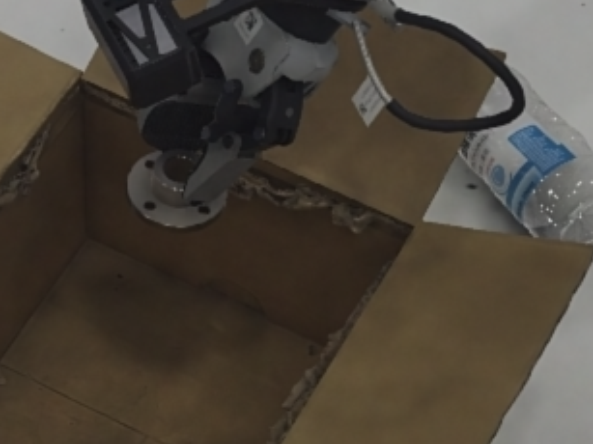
Estimate the distance that separates the surface at (x=501, y=122) and the surface at (x=219, y=244). (Unit: feet) Digits only.
1.1
If you stretched a string from the surface at (x=188, y=8) straight to the surface at (x=321, y=130), how long would it be? (Unit: feet) Digits only.
0.4
The surface at (x=284, y=93) closer than the surface at (x=163, y=253)? Answer yes or no.
Yes.
Compute the norm of the vector from the surface at (x=284, y=93) to the surface at (x=522, y=369). (Unit: feet) Digits only.
0.6
